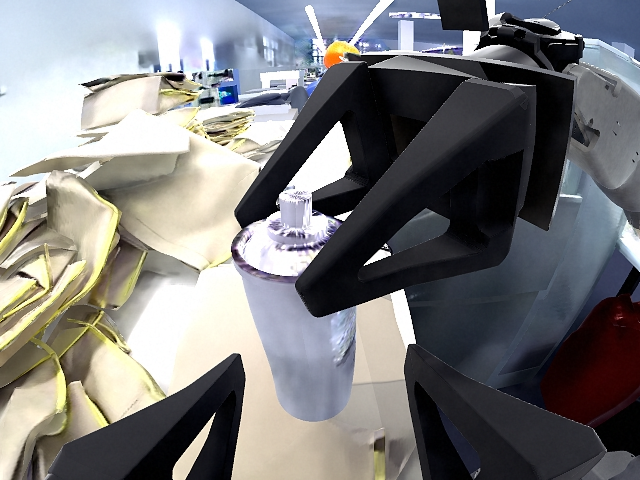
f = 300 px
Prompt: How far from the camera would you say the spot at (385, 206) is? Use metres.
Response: Close to 0.069 metres.

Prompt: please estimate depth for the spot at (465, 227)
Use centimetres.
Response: I'd estimate 9.7 centimetres.

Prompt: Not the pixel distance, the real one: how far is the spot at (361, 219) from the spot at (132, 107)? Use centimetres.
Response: Close to 82.5 centimetres.

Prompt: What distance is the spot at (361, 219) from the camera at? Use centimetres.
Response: I'd say 7.1 centimetres.

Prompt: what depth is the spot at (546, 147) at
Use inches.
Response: It's roughly 3.3 inches from the lens.

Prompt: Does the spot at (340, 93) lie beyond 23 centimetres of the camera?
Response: no

